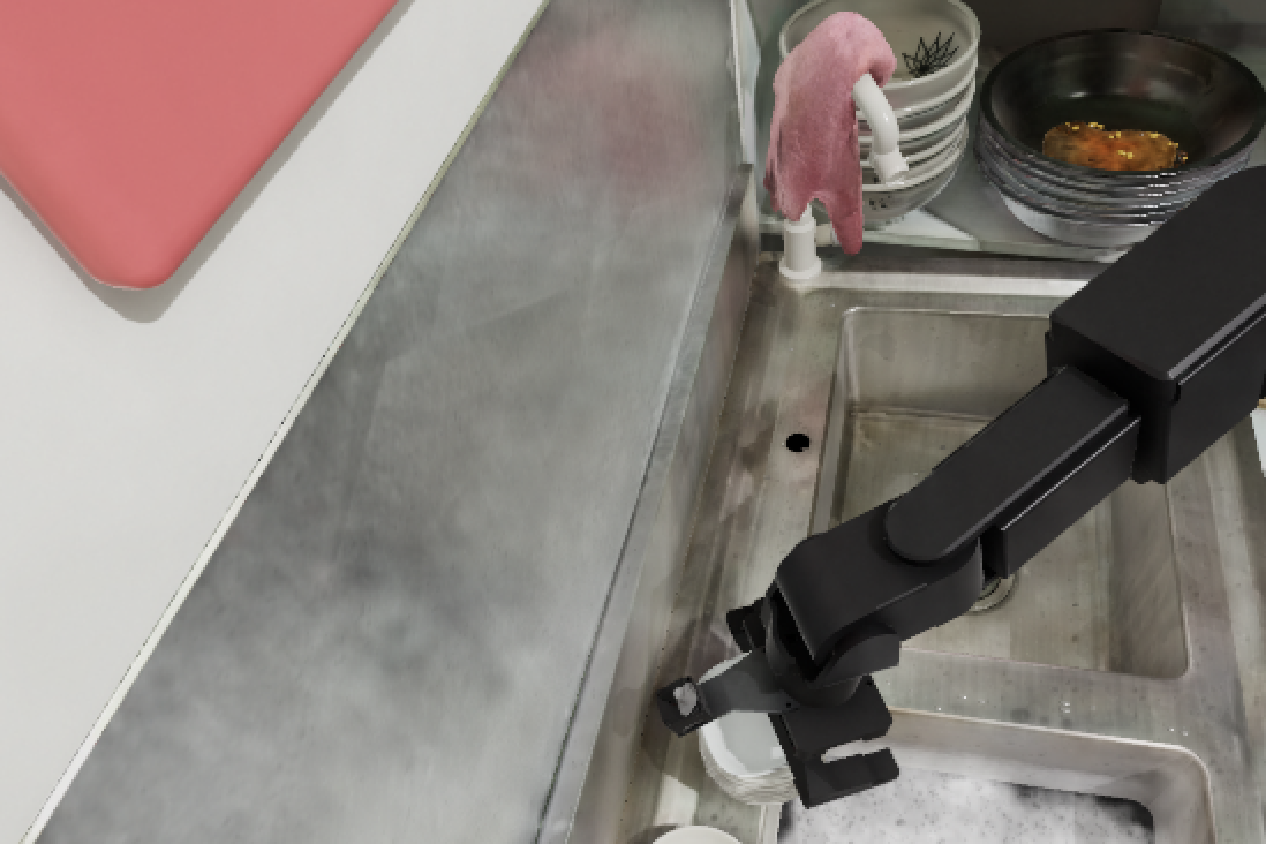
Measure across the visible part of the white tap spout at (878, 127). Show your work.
Real size ≈ 8.7 cm
Opposite edges: (865, 73), (893, 186)
Size in the image = √((893 − 865)² + (186 − 73)²) = 116 px
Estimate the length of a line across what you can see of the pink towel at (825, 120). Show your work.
Real size ≈ 15.1 cm
Opposite edges: (810, 200), (846, 11)
Size in the image = √((846 − 810)² + (200 − 11)²) = 192 px
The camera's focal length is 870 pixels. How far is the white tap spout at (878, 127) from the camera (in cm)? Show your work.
Distance from the camera = focal length × real size ÷ size in the image = 870 × 8.7 ÷ 116 = 65.2 cm
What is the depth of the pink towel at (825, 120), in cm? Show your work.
Distance from the camera = focal length × real size ÷ size in the image = 870 × 15.1 ÷ 192 = 68.4 cm
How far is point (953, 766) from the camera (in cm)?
74.1
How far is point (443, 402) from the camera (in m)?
0.369
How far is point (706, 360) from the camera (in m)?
0.777
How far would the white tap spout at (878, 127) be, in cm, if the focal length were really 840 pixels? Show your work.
Distance from the camera = focal length × real size ÷ size in the image = 840 × 8.7 ÷ 116 = 63.0 cm
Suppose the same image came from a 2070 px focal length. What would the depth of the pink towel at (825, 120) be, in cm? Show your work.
Distance from the camera = focal length × real size ÷ size in the image = 2070 × 15.1 ÷ 192 = 162.8 cm
